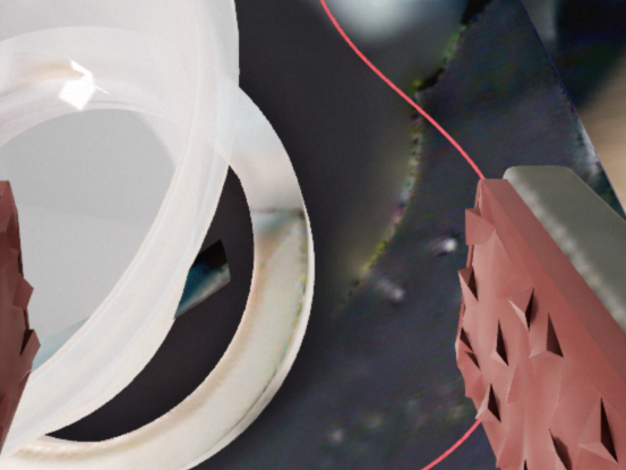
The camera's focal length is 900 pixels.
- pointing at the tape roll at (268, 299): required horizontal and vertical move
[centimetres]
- Move 0.5 cm right and 5.3 cm down.
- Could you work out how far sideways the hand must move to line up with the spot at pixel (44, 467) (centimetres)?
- Maybe 4.0 cm left.
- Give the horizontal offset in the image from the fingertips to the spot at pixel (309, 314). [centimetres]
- Probably 1.5 cm right.
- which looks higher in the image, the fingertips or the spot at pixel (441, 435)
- The fingertips are higher in the image.
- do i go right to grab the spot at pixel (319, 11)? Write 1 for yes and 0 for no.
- 1
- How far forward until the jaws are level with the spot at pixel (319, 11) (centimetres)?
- Approx. 15.3 cm.
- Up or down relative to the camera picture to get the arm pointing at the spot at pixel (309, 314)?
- The gripper should go down.
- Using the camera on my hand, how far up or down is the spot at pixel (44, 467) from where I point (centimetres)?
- 8.2 cm down.
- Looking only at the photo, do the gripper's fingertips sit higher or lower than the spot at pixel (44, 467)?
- In the photo, the gripper's fingertips appear higher than the spot at pixel (44, 467).
